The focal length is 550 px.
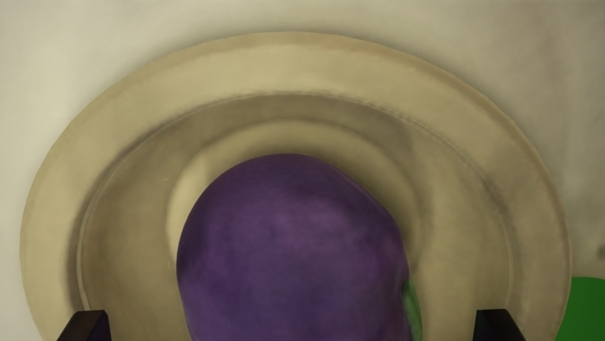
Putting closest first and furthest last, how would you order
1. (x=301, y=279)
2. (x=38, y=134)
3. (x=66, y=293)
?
(x=301, y=279) → (x=66, y=293) → (x=38, y=134)

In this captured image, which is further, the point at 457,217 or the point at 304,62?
the point at 457,217

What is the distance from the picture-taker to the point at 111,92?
0.136 m

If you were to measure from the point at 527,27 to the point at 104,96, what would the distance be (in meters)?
0.121

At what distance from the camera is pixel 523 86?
0.172 m

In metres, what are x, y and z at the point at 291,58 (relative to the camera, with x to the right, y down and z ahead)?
(-0.003, -0.026, 0.130)

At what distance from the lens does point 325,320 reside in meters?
0.132

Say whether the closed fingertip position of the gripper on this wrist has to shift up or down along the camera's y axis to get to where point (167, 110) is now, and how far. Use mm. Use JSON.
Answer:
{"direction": "up", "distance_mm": 50}

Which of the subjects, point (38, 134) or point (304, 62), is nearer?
point (304, 62)

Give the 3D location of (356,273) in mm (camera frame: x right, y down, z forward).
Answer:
(13, 25, 134)

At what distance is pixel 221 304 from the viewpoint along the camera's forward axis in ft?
0.446

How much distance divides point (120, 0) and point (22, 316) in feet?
0.432

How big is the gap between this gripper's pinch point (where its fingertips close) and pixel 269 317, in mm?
15

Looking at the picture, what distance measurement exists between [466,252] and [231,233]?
8.6cm

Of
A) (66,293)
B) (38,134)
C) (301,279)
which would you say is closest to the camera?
(301,279)

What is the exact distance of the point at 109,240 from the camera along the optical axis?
0.178m

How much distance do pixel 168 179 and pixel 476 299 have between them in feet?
0.356

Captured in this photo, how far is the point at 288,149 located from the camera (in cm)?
18.1

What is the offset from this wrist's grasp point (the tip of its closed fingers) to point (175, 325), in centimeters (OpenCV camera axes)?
(-4.5, 2.1, 5.7)

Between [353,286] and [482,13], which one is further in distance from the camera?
[482,13]

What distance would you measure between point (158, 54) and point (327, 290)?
0.297 feet

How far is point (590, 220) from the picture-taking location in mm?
192

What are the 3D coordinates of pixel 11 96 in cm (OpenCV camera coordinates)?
(-9.3, -2.4, 17.7)

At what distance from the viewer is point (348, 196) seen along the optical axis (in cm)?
14.3

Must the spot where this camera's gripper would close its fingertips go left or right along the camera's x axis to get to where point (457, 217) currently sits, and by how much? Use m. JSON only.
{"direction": "right", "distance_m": 0.052}

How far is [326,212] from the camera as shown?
13.6cm
